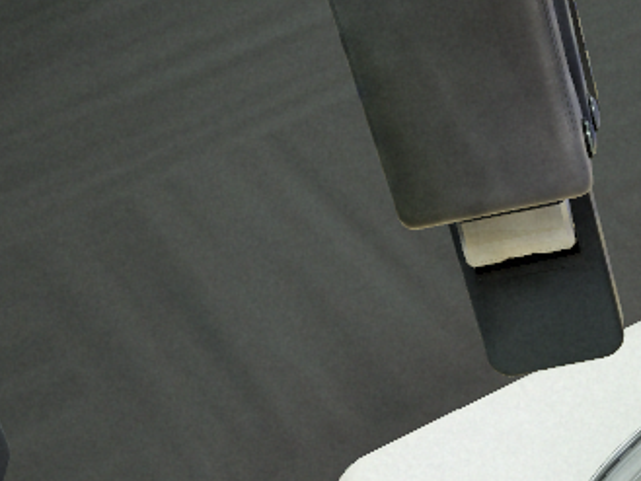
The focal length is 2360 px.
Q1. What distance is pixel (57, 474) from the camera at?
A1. 2.03 meters.

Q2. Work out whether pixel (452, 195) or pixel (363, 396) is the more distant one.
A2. Pixel (363, 396).

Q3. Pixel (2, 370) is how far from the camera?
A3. 2.17 meters.

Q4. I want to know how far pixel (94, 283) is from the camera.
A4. 2.25 meters.

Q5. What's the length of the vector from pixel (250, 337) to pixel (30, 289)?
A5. 0.26 meters.

